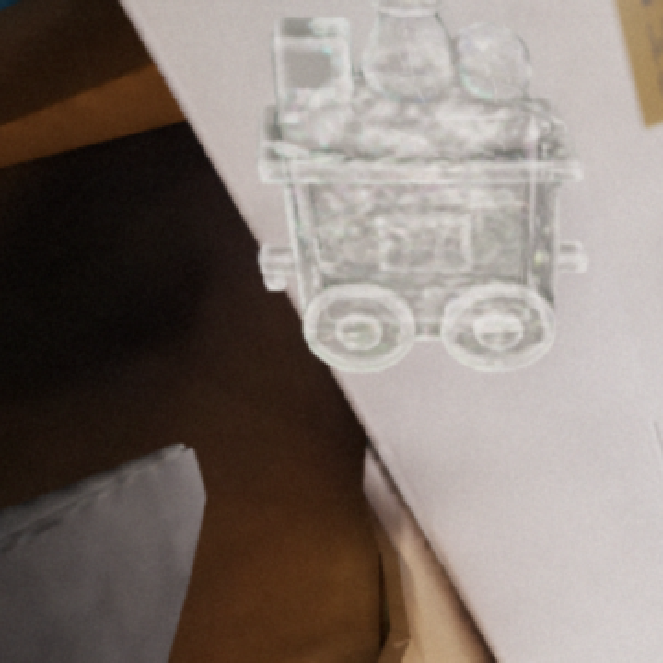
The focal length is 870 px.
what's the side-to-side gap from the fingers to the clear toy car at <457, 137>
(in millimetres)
Right by 3 mm.
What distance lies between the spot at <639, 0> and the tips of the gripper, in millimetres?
About 102 mm.
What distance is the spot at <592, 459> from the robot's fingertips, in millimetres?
About 132 mm.
